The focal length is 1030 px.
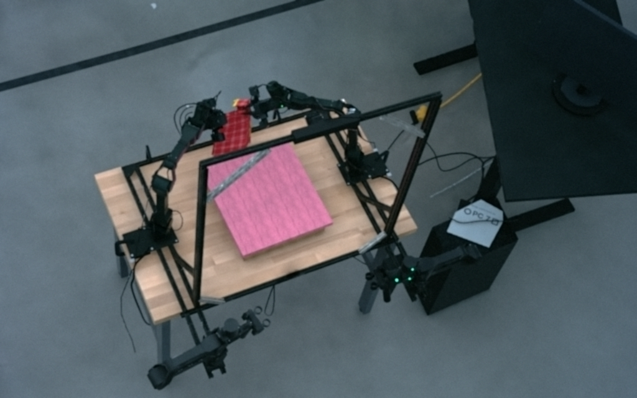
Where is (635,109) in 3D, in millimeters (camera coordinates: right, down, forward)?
(1440, -408, 4699)

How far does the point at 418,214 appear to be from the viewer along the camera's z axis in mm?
5669

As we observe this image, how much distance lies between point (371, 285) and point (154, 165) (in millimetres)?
1131

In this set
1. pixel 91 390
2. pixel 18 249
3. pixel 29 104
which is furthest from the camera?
pixel 29 104

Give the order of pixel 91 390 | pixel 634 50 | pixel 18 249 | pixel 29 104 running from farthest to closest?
pixel 29 104 > pixel 18 249 > pixel 91 390 > pixel 634 50

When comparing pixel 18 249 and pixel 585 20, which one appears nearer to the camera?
pixel 585 20

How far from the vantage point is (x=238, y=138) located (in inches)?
178.24

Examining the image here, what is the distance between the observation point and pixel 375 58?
244.44 inches

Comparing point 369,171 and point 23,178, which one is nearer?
point 369,171

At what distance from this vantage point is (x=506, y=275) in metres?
5.541

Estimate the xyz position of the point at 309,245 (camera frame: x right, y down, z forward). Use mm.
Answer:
(-39, 203, 4462)

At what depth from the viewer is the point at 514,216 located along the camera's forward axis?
569.0 cm

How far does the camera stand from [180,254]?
14.316ft

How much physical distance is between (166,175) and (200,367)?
1.057 meters

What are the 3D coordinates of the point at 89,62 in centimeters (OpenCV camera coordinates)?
(-131.3, -78.2, 592.6)

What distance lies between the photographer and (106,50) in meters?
5.988

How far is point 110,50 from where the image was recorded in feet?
19.651

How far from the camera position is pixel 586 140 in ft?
15.714

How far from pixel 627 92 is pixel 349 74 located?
1906 mm

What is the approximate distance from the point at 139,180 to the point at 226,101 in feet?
4.874

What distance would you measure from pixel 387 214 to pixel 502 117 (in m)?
0.735

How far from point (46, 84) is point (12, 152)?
0.483 metres

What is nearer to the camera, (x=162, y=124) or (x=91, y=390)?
(x=91, y=390)
